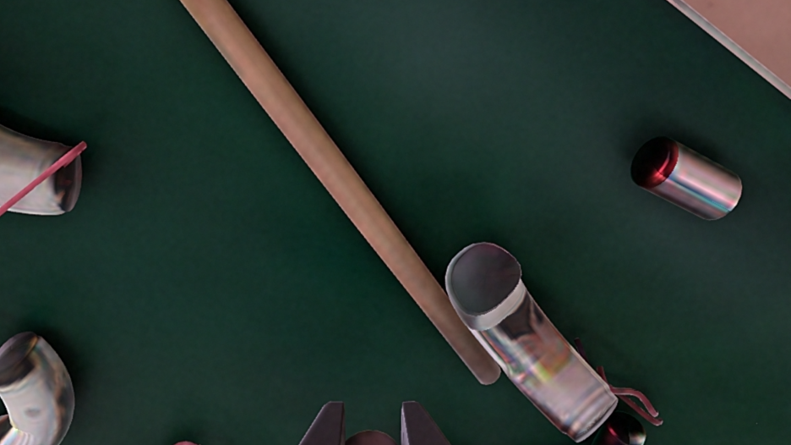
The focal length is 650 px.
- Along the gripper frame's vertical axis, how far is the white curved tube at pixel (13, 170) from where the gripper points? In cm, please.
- up 3.8 cm
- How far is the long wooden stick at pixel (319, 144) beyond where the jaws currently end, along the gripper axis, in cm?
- 3.1 cm
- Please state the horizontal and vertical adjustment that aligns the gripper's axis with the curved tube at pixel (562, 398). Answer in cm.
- right 4.2 cm, then down 1.6 cm
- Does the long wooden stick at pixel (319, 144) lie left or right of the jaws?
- left
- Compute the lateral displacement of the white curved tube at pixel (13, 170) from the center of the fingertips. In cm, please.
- left 6.6 cm
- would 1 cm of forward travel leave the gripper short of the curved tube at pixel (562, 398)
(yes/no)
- yes
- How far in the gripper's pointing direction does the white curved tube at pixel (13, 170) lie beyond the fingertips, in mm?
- 24 mm
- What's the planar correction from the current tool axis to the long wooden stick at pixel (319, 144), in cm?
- left 1.0 cm, then up 4.1 cm
